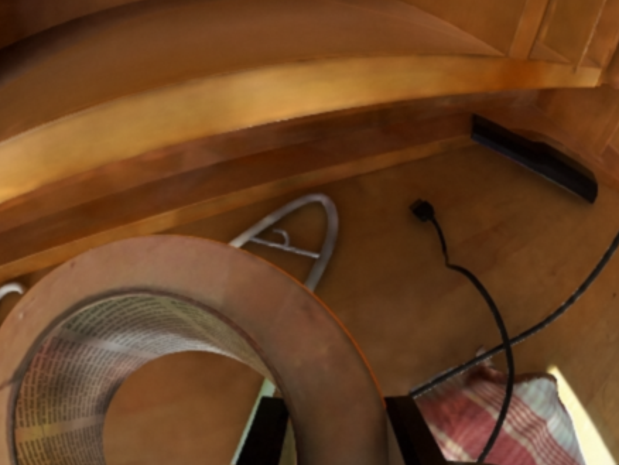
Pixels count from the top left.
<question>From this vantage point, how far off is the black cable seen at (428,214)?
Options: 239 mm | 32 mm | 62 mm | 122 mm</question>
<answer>239 mm</answer>
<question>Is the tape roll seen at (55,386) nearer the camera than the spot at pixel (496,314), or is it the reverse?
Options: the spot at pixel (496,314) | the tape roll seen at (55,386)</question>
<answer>the tape roll seen at (55,386)</answer>
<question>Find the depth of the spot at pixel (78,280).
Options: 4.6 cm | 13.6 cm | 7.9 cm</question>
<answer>7.9 cm</answer>
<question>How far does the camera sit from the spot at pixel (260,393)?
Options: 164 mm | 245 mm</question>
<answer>164 mm</answer>
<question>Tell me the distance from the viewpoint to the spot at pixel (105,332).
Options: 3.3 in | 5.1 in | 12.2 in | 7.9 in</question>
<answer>3.3 in</answer>
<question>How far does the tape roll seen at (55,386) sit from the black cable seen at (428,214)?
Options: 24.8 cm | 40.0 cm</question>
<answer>24.8 cm</answer>
